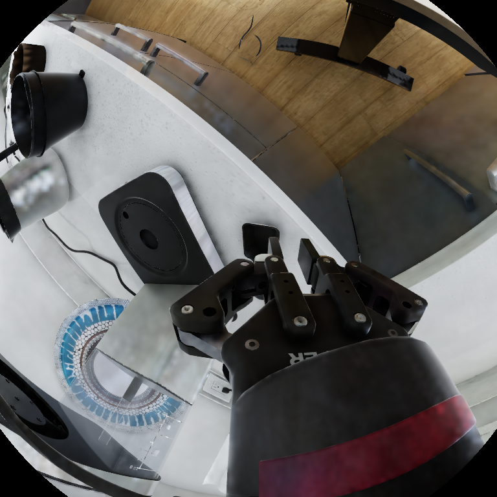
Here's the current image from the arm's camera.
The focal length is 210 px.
[request] Tell me the along-axis distance from the gripper's tips to the filter basket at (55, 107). Round it.
[reply] Approximately 6 cm.
[request] I'd like the distance from the camera to the surface at (167, 153). Round it.
[reply] Approximately 23 cm.
[request] Tell me how far the end effector's fingertips are from the surface at (160, 90). Round it.
[reply] Approximately 25 cm.
[request] How far is the surface at (151, 281) in front of your fingers, counting only the direction they point? Round it.
[reply] Approximately 13 cm.
